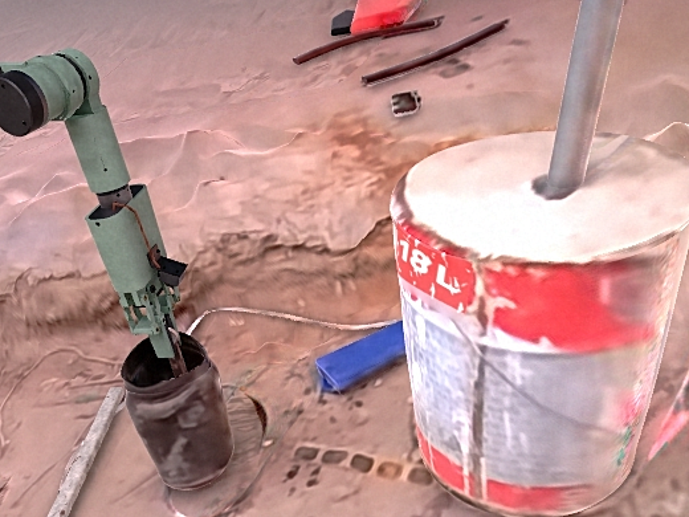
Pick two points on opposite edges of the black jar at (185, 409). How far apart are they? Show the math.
Physical span: about 11.9 cm
Edges: (132, 421), (224, 401)
Span in the image = sqrt((224 - 132)^2 + (421 - 401)^2) = 94 px
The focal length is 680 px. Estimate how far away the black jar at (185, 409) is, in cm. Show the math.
Depth = focal length * physical span / span in the image = 680 * 11.9 / 94 = 86.1 cm
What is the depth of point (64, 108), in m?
0.67
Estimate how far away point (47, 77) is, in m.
0.65
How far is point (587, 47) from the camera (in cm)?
58.6
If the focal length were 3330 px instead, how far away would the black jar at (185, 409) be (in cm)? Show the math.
Depth = focal length * physical span / span in the image = 3330 * 11.9 / 94 = 421.6 cm
